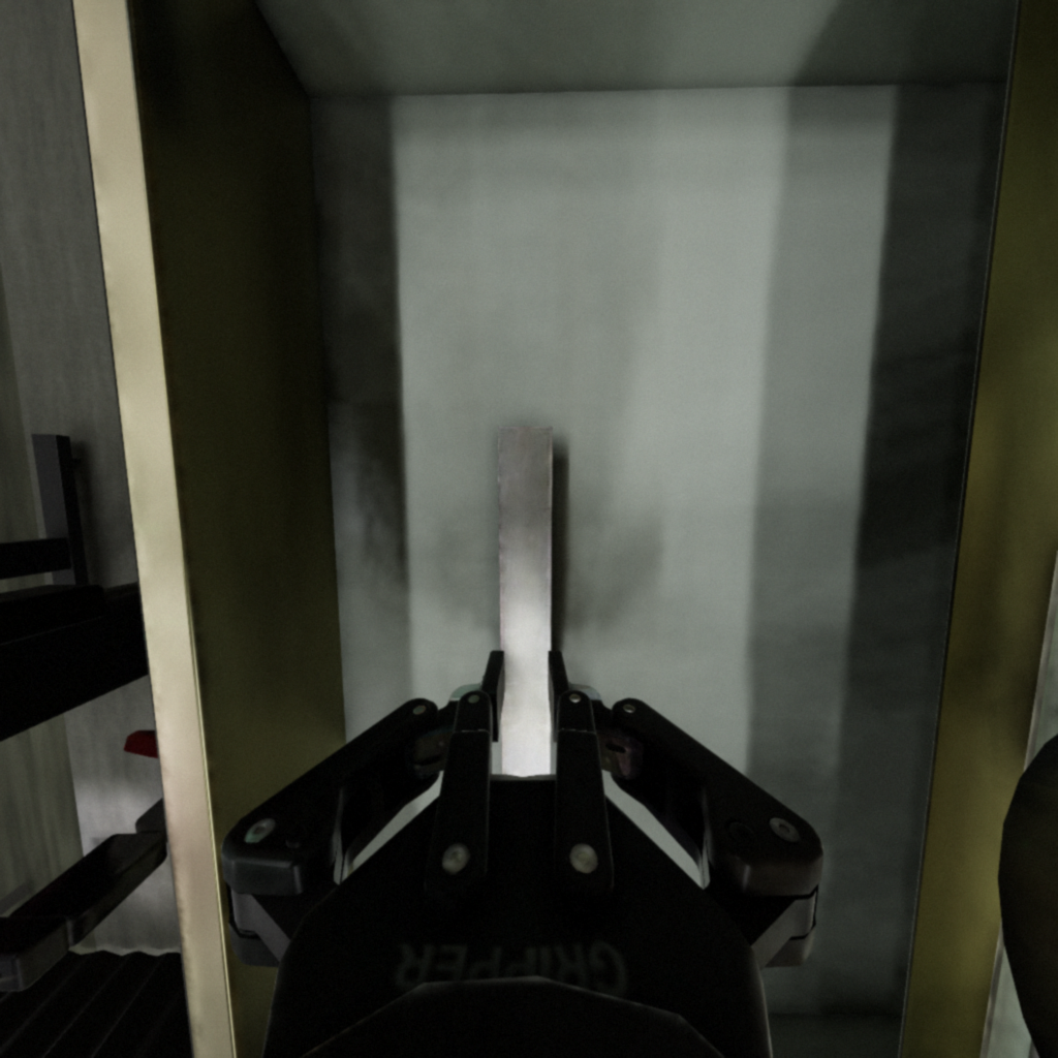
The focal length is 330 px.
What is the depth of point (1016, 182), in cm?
7.7
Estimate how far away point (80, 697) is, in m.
0.271
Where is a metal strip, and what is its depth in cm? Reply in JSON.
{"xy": [532, 643], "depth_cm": 16.4}
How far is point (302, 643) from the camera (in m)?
0.152
